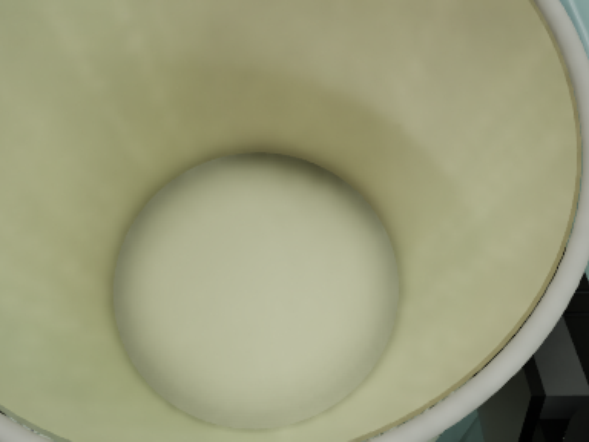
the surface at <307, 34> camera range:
12.2 centimetres.
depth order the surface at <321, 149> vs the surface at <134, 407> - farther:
The surface at <321, 149>.
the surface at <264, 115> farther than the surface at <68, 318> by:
2.3 centimetres.
